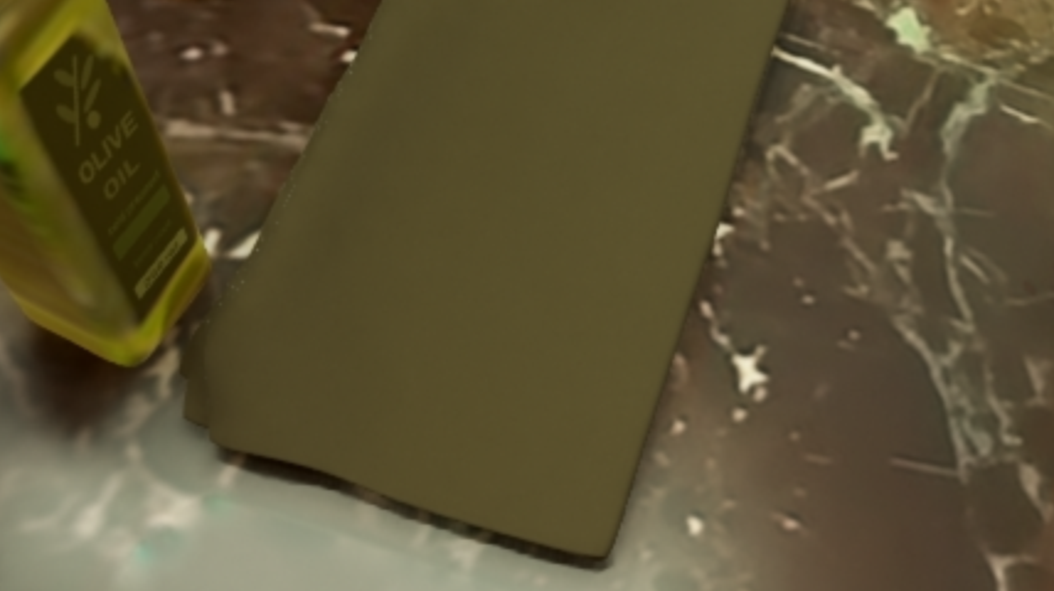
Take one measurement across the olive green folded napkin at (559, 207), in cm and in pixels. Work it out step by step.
True size ≈ 13.3 cm
Edges: (315, 127), (706, 256)
Apparent size = √((706 - 315)² + (256 - 127)²) = 412 px
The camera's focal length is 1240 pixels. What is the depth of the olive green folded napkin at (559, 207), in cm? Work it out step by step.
Depth = focal length × true size / apparent size = 1240 × 13.3 / 412 = 40.0 cm
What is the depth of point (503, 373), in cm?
36.8
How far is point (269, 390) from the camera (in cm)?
35.1
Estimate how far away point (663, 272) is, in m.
0.391
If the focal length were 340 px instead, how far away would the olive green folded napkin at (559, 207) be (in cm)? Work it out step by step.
Depth = focal length × true size / apparent size = 340 × 13.3 / 412 = 11.0 cm
